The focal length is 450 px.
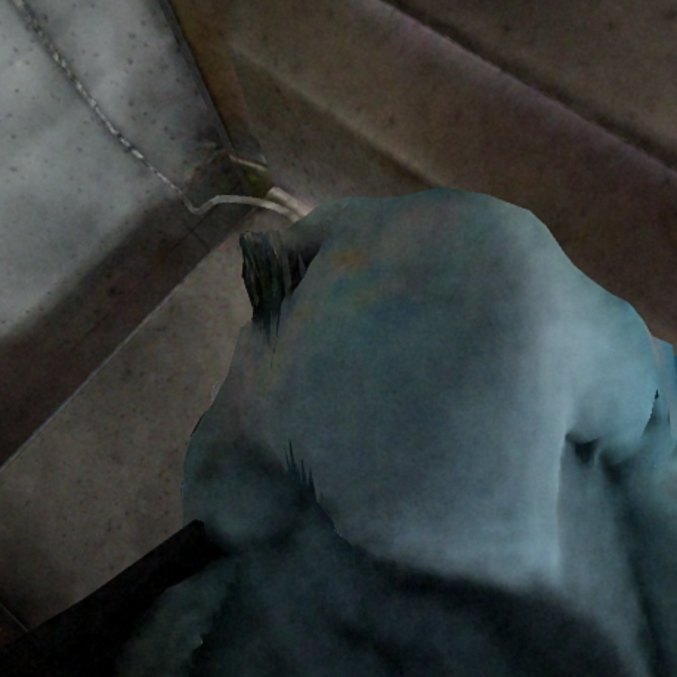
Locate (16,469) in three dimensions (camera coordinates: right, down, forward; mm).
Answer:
(-204, 83, 295)

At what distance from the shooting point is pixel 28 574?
0.28m

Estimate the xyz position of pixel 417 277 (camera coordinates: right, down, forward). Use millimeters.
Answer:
(11, -8, 60)

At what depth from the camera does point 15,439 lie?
62.7cm

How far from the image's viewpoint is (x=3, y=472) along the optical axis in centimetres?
29.5

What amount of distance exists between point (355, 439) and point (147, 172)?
549 millimetres

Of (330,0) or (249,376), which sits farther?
(330,0)

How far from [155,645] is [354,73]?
213mm

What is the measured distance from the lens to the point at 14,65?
0.35 meters

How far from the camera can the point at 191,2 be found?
0.948 feet

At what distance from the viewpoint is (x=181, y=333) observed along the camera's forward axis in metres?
0.31

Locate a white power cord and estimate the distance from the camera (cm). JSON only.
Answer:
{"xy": [247, 200], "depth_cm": 33.0}

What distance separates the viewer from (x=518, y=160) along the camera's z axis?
0.18 m

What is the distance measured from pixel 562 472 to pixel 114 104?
50.7 cm

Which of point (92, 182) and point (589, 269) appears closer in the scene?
point (589, 269)

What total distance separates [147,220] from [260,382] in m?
0.56

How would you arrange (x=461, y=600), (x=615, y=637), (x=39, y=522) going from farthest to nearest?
(x=39, y=522) → (x=461, y=600) → (x=615, y=637)

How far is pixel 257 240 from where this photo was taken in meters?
0.10
